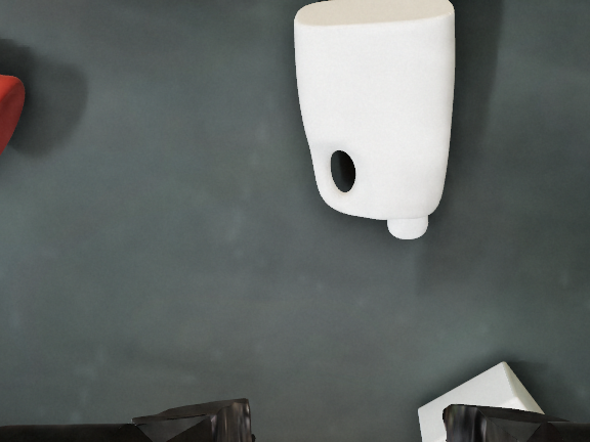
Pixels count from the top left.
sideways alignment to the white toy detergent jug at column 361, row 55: Right: 0.3 cm
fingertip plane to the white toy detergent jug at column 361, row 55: 1.2 cm
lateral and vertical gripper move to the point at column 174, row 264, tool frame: Left: 5.7 cm, up: 2.9 cm
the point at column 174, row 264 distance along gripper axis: 6.5 cm
